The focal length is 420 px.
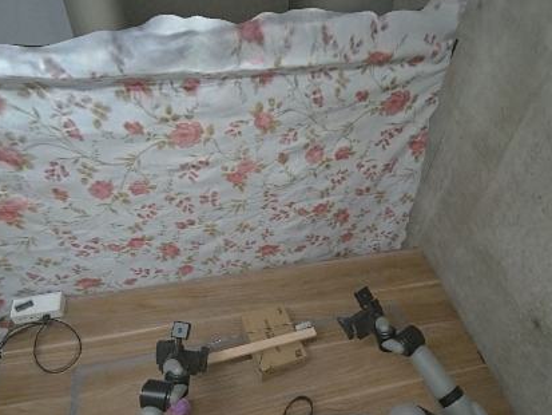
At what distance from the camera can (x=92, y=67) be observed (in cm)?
94.0

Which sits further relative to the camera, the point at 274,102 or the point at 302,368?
the point at 302,368

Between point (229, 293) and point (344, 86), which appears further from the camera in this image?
point (229, 293)

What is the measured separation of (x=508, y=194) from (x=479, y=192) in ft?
0.433

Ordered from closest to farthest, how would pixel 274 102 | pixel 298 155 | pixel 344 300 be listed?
pixel 274 102
pixel 298 155
pixel 344 300

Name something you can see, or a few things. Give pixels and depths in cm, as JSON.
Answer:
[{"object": "brown cardboard box", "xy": [277, 356], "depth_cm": 126.5}, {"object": "white power box", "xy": [42, 311], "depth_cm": 137.6}]

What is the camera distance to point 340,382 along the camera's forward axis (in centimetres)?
128.0

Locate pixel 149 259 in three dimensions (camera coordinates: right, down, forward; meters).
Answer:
(-0.413, 0.170, 1.422)

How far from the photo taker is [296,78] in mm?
1117

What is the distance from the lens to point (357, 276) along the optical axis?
1576 mm

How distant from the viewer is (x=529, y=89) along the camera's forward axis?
3.579ft

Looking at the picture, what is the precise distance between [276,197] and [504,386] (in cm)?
92.7

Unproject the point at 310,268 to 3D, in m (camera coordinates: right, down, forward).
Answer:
(0.134, 0.231, 1.595)

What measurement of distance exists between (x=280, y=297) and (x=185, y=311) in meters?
0.325

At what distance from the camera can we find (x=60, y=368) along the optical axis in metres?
1.291

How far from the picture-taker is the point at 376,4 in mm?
1986

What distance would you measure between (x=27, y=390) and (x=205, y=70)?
1025mm

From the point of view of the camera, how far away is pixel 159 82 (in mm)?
1043
